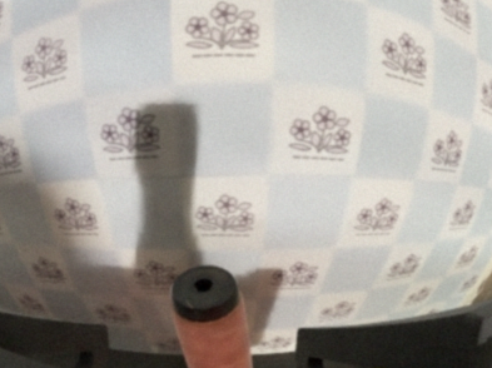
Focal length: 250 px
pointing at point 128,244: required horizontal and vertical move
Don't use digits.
Forty-five millimetres left, thirty-six millimetres up.
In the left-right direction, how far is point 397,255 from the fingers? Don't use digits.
One hundred twenty-six millimetres right.
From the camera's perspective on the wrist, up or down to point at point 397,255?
Up.
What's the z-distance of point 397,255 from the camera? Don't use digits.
One hundred forty-one millimetres.
